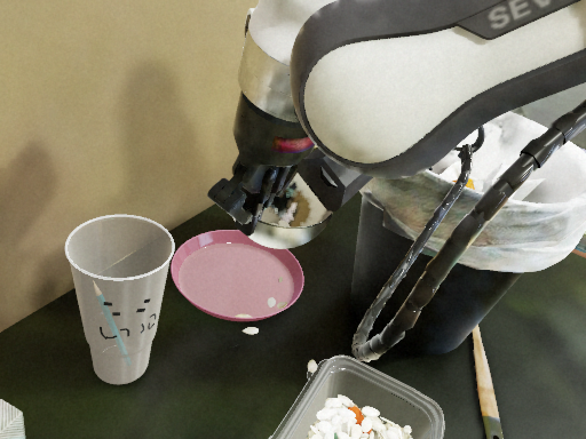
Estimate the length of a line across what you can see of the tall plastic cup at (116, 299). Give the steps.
True size ≈ 8.2 cm
Edges: (79, 308), (164, 288)
Size in the image = √((164 − 79)² + (308 − 288)²) = 87 px
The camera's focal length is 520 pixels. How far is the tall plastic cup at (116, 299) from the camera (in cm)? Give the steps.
Distance = focal length × true size ÷ size in the image = 520 × 8.2 ÷ 87 = 49.0 cm
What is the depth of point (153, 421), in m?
0.540
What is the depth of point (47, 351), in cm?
58.5
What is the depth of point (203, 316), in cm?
67.3
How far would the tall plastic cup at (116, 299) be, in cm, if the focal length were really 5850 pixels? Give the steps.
Distance = focal length × true size ÷ size in the image = 5850 × 8.2 ÷ 87 = 551.4 cm
